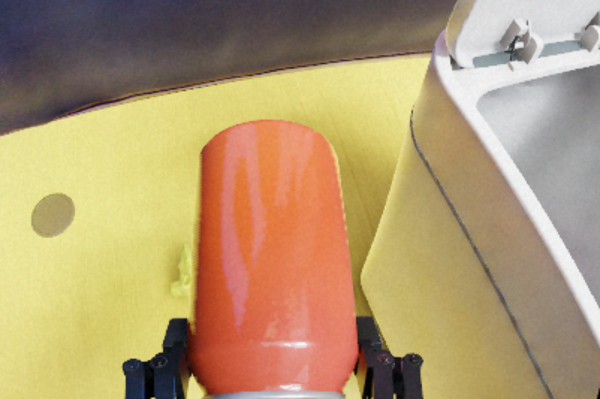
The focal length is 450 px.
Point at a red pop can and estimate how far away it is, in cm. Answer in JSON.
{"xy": [288, 277], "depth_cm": 14.8}
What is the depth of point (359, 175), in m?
0.500
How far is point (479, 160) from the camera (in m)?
0.170
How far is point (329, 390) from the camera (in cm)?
14.3
